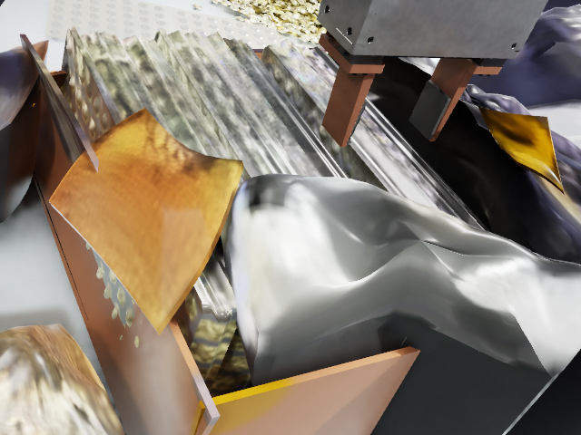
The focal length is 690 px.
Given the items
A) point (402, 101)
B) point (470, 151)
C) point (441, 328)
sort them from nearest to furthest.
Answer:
point (441, 328) < point (470, 151) < point (402, 101)

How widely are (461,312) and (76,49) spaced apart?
0.31 metres

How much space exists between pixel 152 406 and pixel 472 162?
0.28 m

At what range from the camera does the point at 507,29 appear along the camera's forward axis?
451mm

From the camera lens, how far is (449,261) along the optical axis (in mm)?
370

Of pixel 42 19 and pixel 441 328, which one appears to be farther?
pixel 42 19

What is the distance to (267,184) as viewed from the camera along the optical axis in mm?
347

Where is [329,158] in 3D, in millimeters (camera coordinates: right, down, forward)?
(26, -40, 465)

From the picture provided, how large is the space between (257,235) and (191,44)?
23.9 centimetres

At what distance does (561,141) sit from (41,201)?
0.39 m

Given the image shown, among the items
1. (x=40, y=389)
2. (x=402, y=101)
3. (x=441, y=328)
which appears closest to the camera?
(x=40, y=389)

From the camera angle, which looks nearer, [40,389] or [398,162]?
[40,389]

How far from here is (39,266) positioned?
47.9cm

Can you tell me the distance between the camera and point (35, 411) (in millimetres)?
328

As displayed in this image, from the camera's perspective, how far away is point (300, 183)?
0.35 metres

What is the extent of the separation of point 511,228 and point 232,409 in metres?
0.22

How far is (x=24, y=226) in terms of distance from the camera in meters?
0.51

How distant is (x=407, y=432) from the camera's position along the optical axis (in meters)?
0.41

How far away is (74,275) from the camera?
0.47m

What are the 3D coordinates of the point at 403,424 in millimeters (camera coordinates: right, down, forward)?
(66, 122, 405)

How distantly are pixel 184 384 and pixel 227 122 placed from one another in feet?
0.64

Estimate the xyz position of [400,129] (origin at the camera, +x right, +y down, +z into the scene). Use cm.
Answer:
(9.1, -7.3, 56.7)

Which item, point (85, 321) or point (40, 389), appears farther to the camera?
point (85, 321)
